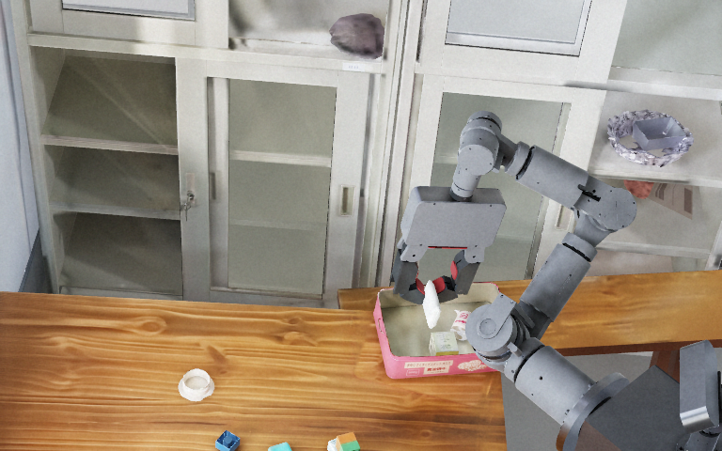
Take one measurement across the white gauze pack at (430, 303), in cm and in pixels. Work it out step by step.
Real size ≈ 7.8 cm
Edge pixels: (426, 285), (436, 324)
Size in the image = √((436 − 426)² + (324 − 285)²) = 40 px
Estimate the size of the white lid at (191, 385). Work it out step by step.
Real size ≈ 6.6 cm
Edge pixels: (178, 385), (214, 385)
Size in the image = 214 − 178 = 36 px
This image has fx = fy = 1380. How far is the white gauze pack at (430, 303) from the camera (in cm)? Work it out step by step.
Distance = focal length × real size / size in the image = 1380 × 7.8 / 40 = 269.1 cm
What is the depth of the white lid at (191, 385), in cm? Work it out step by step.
Distance = focal length × real size / size in the image = 1380 × 6.6 / 36 = 253.0 cm
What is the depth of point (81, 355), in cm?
264.0
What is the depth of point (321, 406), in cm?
259.4
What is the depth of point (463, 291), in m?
2.71
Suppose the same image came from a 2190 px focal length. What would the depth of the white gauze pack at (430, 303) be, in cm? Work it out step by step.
Distance = focal length × real size / size in the image = 2190 × 7.8 / 40 = 427.1 cm
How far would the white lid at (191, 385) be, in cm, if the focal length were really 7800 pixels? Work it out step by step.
Distance = focal length × real size / size in the image = 7800 × 6.6 / 36 = 1430.0 cm
